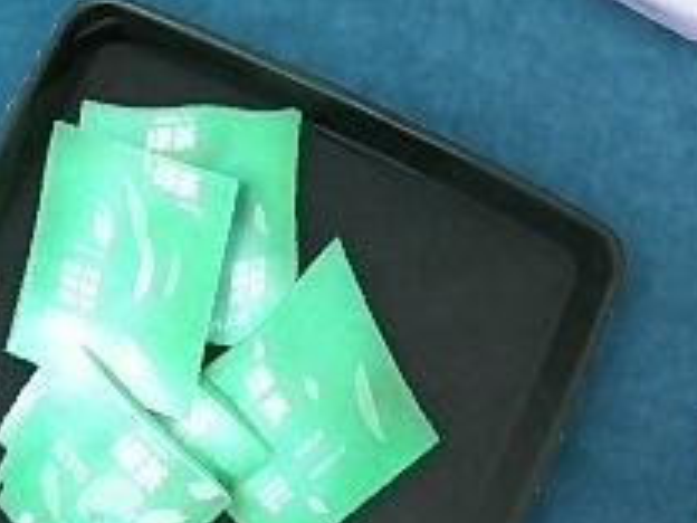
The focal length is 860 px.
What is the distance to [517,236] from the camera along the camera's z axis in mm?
401

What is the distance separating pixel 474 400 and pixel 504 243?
0.074 meters

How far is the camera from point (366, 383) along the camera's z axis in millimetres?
378

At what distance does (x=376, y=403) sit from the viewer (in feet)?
1.240

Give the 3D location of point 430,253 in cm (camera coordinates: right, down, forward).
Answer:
(3.7, -0.4, 39.4)

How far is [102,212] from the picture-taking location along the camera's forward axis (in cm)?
36.1

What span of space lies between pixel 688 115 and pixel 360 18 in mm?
175

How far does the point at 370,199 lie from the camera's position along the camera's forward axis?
0.392 meters

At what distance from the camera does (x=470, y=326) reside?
0.394m

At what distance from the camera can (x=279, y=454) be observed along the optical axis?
0.369 m

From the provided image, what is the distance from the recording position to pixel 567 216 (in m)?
0.377

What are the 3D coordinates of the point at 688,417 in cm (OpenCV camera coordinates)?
(17.4, 7.3, 40.9)

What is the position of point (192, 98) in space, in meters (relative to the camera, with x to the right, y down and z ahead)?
(-0.069, -0.075, 0.384)

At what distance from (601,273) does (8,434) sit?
277mm

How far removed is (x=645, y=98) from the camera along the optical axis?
420 mm

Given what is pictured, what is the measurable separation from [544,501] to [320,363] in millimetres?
129
